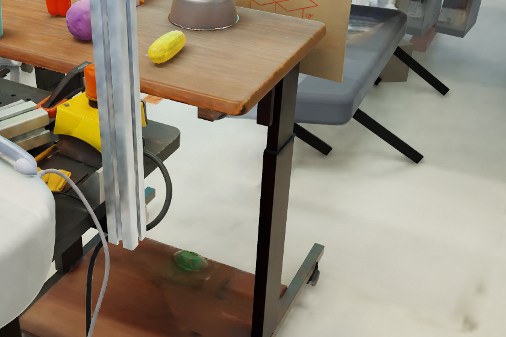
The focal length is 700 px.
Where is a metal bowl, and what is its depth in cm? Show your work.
Pixel: (193, 0)
Edge pixels: (171, 6), (235, 6)
Apparent size = 235 − 171 = 64 px
True size ≈ 10.6 cm
Distance from the camera = focal length × true size / apparent size = 700 × 10.6 / 64 = 115.9 cm
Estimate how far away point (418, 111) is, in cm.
255.2
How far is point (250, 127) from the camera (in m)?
2.420
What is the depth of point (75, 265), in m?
1.669
